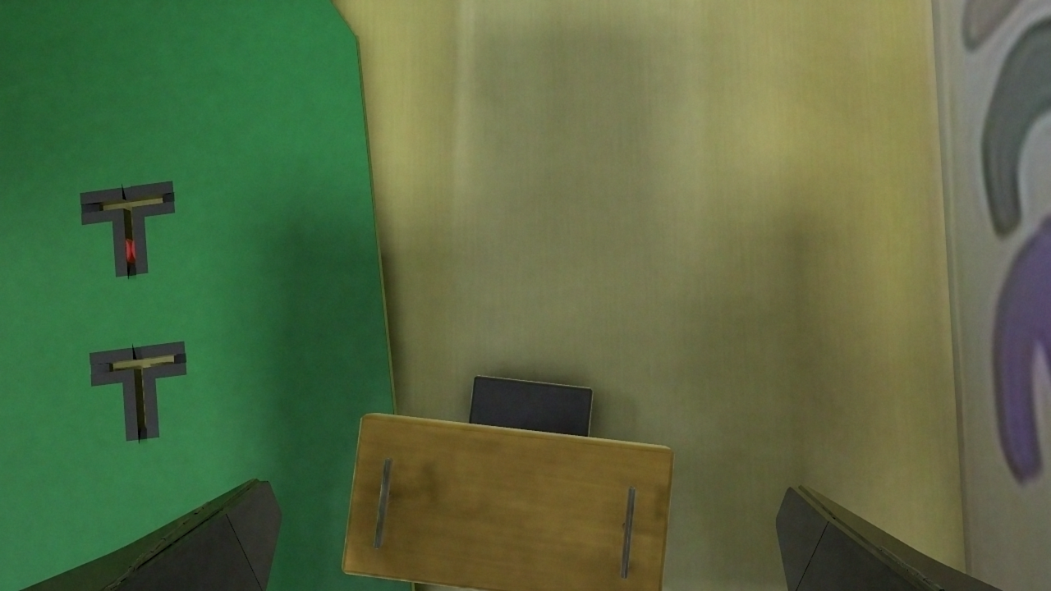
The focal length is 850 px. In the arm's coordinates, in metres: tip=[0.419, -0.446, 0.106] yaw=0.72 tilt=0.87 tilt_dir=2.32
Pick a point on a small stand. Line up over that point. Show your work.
Small stand: at (479, 492)
Going straight down, the gripper lands at: (530, 464)
Gap right in the picture ≈ -0.010 m
Gap up in the picture ≈ -0.006 m
Picture right, in the arm's axes = (cos(yaw), sin(yaw)) = (cos(0.72), sin(0.72)) = (0.752, 0.659)
Picture up, in the arm's axes = (-sin(yaw), cos(yaw)) = (-0.659, 0.752)
Move = gap right * picture right + gap up * picture up = -0.010 * (0.752, 0.659) + (-0.006) * (-0.659, 0.752) = (-0.004, -0.011) m
New position = tip + move = (0.419, -0.446) + (-0.004, -0.011) = (0.415, -0.457) m
Length of the move = sqrt((-0.004)^2 + (-0.011)^2) = 0.012 m
Lined up before the move (within 0.02 m)? 0.012 < 0.02, so yes
